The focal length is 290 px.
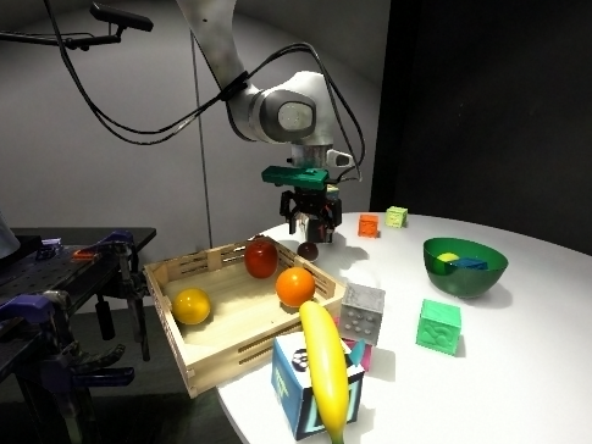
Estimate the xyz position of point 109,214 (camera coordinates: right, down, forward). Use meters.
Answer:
(-0.962, -0.041, 1.489)

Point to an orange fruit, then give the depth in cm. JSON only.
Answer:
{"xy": [289, 294], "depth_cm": 49.2}

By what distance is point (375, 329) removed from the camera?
365 mm

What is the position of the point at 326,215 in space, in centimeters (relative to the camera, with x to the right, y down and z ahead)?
(6.9, -1.5, 64.9)

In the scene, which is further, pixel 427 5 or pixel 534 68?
pixel 427 5

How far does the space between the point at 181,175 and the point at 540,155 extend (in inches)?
59.36

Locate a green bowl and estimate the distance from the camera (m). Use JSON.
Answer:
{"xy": [464, 283], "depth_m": 0.530}

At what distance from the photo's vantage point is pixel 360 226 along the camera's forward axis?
86.1cm

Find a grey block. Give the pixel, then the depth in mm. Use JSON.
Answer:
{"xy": [359, 318], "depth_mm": 365}

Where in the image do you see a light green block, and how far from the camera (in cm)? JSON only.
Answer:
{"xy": [397, 212], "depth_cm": 93.6}

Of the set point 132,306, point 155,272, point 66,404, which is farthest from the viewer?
point 132,306

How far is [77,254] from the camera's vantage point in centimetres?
56.1

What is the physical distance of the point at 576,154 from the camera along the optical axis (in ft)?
2.753

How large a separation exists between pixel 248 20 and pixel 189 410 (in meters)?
1.696

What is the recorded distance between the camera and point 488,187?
1135 millimetres

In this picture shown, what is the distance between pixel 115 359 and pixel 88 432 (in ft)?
1.287

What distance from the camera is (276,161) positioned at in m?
1.589

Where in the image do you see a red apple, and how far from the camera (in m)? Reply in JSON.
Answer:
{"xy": [256, 262], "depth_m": 0.582}

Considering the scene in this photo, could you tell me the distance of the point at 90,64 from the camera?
1.273m

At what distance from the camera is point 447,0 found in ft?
4.262

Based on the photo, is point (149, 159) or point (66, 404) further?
point (149, 159)

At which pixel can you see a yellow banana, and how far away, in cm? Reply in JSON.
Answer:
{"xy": [325, 394], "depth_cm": 25.7}

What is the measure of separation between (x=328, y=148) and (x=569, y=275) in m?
0.641
